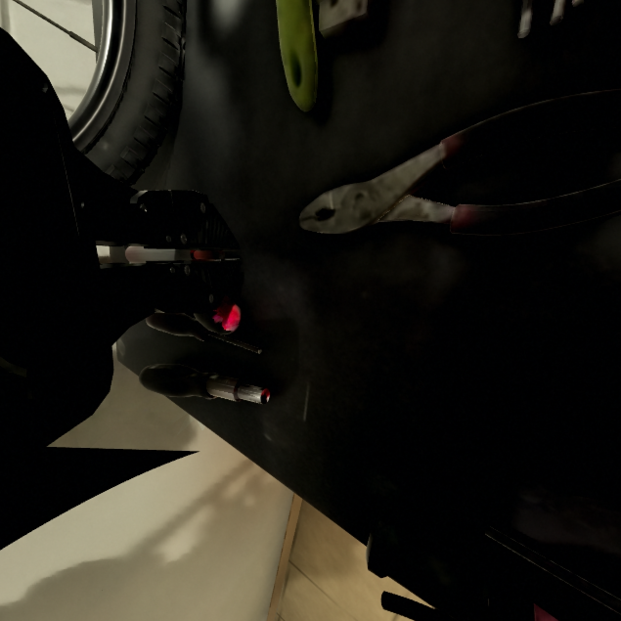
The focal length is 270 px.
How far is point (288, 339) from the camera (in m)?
0.21
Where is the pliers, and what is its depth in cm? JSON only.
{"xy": [522, 126], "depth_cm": 11.0}
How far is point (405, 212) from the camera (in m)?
0.14
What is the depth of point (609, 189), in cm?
10.2
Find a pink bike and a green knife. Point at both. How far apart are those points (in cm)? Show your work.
Pink bike: at (434, 578), depth ≈ 15.5 cm
Green knife: at (299, 24), depth ≈ 14.3 cm
Offset across the image ≈ 31.3 cm
Depth offset = 15.5 - 14.3 = 1.2 cm
Straight-line distance = sqrt(offset across the image^2 + depth offset^2) = sqrt(31.3^2 + 1.2^2) = 31.3 cm
